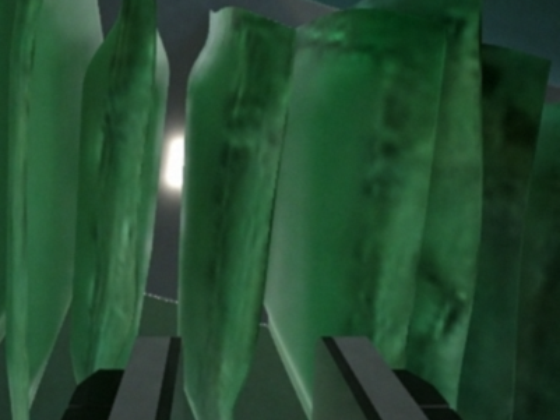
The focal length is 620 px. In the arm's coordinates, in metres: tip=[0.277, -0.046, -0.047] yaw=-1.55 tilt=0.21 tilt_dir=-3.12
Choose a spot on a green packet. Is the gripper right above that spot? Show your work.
Green packet: pixel (231, 183)
Where the gripper would land: (240, 304)
Gap right in the picture ≈ -0.002 m
Gap up in the picture ≈ 0.029 m
Picture right, in the arm's axes = (cos(yaw), sin(yaw)) = (cos(-1.55), sin(-1.55)) = (0.021, -1.000)
Picture up, in the arm's axes = (-sin(yaw), cos(yaw)) = (1.000, 0.021)
Move = gap right * picture right + gap up * picture up = -0.002 * (0.021, -1.000) + 0.029 * (1.000, 0.021) = (0.029, 0.003) m
Goal = tip + move = (0.277, -0.046) + (0.029, 0.003) = (0.306, -0.043) m
Distance to move = sqrt(0.029^2 + 0.003^2) = 0.029 m
Lined up (within 0.02 m)? 0.029 >= 0.02, so no
